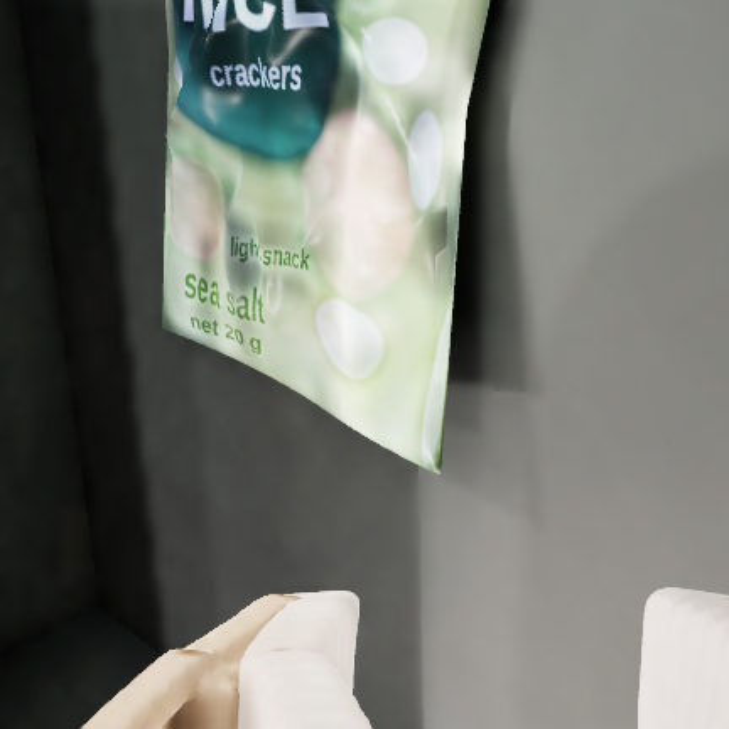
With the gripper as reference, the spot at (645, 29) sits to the right.
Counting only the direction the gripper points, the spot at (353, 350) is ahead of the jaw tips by 8 inches.
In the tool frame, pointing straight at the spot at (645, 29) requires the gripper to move up.
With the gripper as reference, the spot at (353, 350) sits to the left.
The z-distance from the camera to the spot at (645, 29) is 12 inches.
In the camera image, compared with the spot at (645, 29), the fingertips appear lower.
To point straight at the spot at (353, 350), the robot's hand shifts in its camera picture up.
